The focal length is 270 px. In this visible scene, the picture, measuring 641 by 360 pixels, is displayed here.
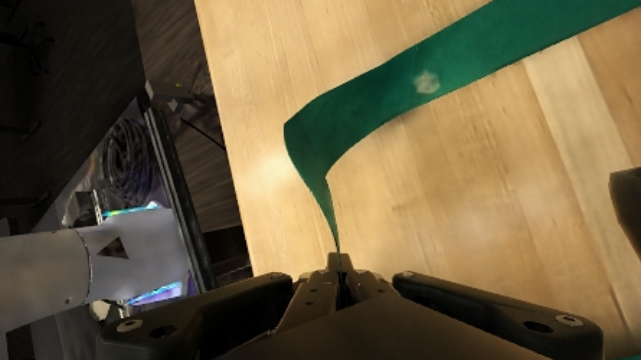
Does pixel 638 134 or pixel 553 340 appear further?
pixel 638 134

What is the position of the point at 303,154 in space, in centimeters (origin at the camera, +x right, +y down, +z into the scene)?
(-0.8, -1.3, 14.0)

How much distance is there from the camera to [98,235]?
39.8 cm

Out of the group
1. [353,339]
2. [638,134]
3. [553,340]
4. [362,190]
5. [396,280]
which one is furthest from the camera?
[362,190]

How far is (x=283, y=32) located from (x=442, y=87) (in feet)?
0.517

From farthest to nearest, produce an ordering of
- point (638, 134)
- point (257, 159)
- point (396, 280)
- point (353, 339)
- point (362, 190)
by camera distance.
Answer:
point (257, 159) > point (362, 190) > point (638, 134) > point (396, 280) > point (353, 339)

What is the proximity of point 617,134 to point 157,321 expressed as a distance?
22.1cm

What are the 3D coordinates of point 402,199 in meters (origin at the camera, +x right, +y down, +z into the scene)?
(0.062, 0.015, 0.197)

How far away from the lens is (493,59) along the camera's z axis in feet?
0.544

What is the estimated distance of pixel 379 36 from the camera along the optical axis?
206 mm

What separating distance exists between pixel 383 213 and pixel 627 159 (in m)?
0.137

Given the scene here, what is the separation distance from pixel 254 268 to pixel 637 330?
27.1 cm

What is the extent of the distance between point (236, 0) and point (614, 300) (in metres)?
0.381

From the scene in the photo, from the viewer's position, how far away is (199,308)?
7.9 cm

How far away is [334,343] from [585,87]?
203 mm

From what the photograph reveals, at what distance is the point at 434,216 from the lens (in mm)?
186

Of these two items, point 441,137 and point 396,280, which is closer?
point 396,280

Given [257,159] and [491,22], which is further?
[257,159]

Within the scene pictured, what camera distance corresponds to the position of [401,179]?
198mm

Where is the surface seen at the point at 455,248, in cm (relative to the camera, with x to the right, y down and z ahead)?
(9.2, 4.6, 17.9)

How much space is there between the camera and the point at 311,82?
23.8 centimetres

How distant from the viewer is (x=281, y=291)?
0.325ft

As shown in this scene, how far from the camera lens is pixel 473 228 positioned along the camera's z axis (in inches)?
6.85
